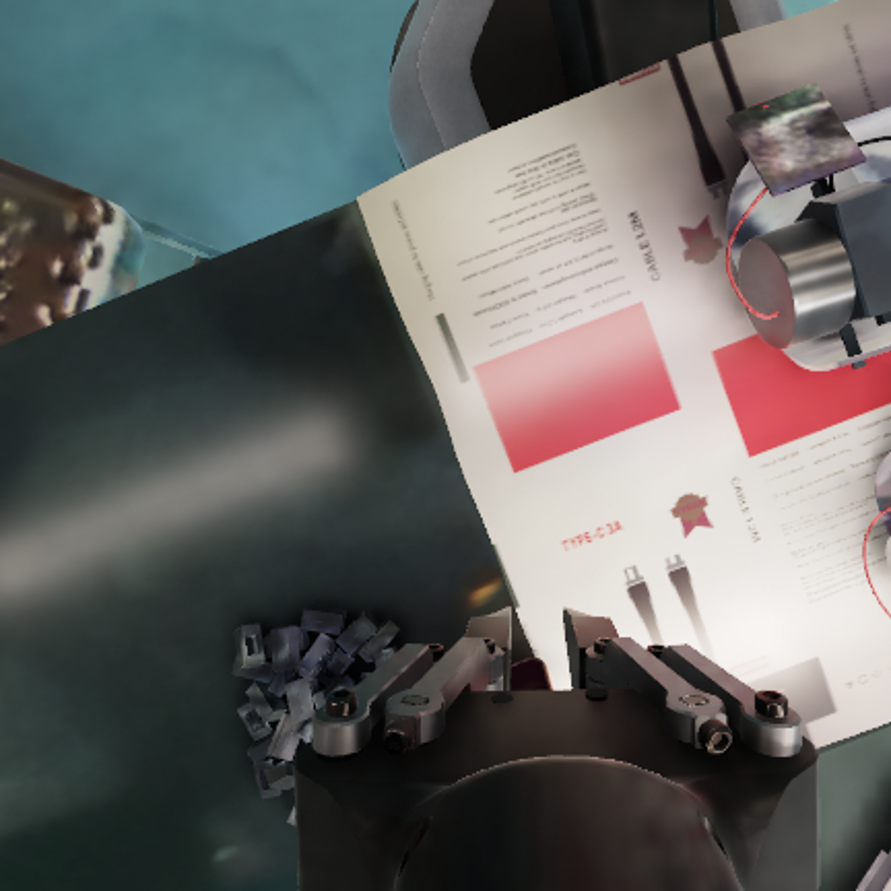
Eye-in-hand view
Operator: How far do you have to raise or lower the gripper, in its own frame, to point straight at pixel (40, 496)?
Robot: 3.3 cm up
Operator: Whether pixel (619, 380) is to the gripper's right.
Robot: Yep
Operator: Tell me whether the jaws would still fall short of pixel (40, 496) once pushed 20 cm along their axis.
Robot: Nope
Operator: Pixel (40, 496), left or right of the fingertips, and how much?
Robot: 24.3 cm left
